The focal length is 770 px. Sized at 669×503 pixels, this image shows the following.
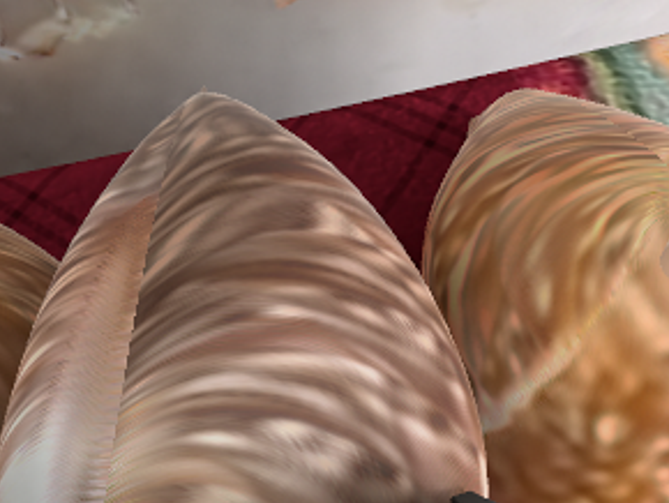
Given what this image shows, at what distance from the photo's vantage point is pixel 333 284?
0.338ft

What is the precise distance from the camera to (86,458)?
0.276 feet

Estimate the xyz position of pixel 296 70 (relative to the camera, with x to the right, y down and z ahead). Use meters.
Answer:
(-0.020, -0.089, 0.380)

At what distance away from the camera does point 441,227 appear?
0.143 meters

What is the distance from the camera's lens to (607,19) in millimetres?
376

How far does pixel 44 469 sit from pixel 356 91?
0.335m

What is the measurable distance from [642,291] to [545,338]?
0.050 ft

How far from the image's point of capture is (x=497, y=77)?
0.761ft

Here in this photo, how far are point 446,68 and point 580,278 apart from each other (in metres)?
0.285

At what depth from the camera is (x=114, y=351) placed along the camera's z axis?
9.3 centimetres

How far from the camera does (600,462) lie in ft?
0.422

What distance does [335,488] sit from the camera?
0.290ft

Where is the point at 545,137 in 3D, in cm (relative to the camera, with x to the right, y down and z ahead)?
(3.8, -2.1, 14.7)

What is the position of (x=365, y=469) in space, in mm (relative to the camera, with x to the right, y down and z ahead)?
(3, 26, 91)

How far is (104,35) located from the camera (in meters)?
0.344

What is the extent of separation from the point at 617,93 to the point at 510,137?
0.091 metres
